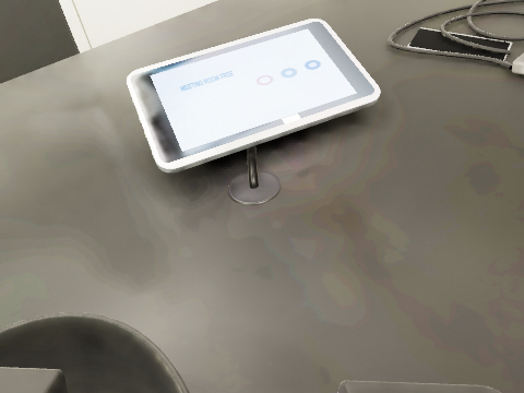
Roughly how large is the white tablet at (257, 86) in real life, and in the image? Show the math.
True size ≈ 26.7 cm
Opposite edges: (142, 125), (353, 55)
Apparent size = sqrt((353 - 142)^2 + (125 - 55)^2) = 222 px
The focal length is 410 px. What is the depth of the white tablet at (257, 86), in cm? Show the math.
Depth = focal length * true size / apparent size = 410 * 26.7 / 222 = 49.3 cm
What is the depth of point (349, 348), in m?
0.271
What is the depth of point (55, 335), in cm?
21.2
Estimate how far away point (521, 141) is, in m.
0.404
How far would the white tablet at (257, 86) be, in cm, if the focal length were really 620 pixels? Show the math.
Depth = focal length * true size / apparent size = 620 * 26.7 / 222 = 74.6 cm
